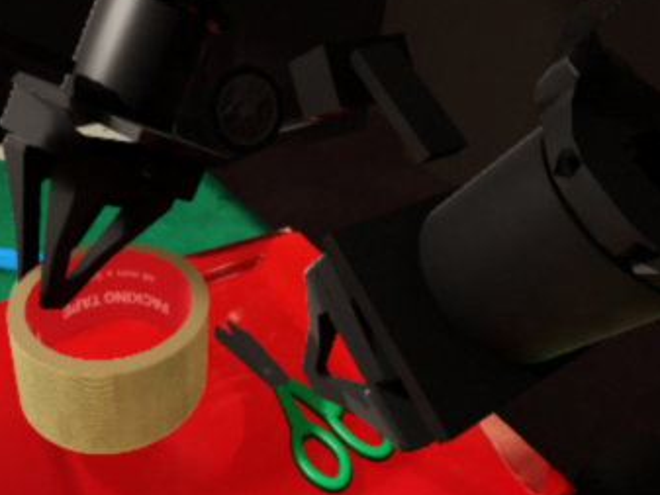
Prompt: Give the 3D distance separating the beige tape roll located at (143, 388) and the green handled scissors located at (324, 409).
A. 200 millimetres
B. 68 millimetres
C. 117 millimetres
Response: C

Prompt: Report the depth value at the beige tape roll located at (143, 388).
A. 127 millimetres
B. 67 millimetres
C. 241 millimetres
D. 35 millimetres
Response: C

Prompt: Camera-to-green handled scissors located at (324, 409) range?
A. 166 millimetres
B. 659 millimetres
C. 331 millimetres
D. 83 millimetres
Response: C

Prompt: Judging from the image, how far is the spot at pixel (377, 44) from the spot at pixel (126, 134)?
A. 104 millimetres
B. 74 millimetres
C. 147 millimetres
Response: A

Prompt: Tell me how far into the scene the spot at pixel (200, 331) sits, measured from the camera.
A. 149 millimetres
B. 260 millimetres
C. 86 millimetres
D. 453 millimetres
Response: B

Prompt: How far away from the viewer does the spot at pixel (420, 272) sit?
A. 198 millimetres
B. 350 millimetres
C. 618 millimetres
D. 112 millimetres
Response: A

Prompt: Camera distance of the spot at pixel (126, 134)?
A. 570 millimetres
B. 220 millimetres
C. 354 millimetres
D. 137 millimetres
Response: B

Prompt: Estimate the distance from the camera to the spot at pixel (386, 456).
A. 318 millimetres
B. 156 millimetres
Response: A

